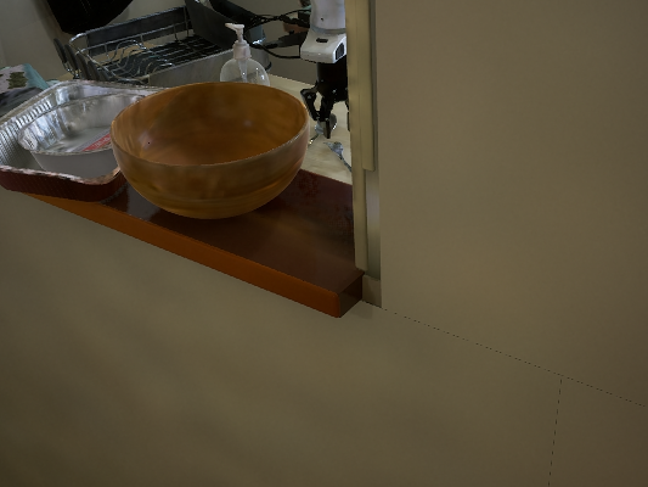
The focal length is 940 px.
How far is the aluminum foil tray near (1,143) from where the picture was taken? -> Around 149 cm.
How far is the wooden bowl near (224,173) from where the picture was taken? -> Around 123 cm.
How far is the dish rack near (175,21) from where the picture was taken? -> Around 225 cm.
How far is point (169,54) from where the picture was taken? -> Around 218 cm.
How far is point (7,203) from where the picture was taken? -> Around 167 cm.
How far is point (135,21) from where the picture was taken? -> Around 219 cm.
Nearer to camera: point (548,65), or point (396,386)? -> point (548,65)
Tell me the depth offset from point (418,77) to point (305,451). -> Around 48 cm deeper.
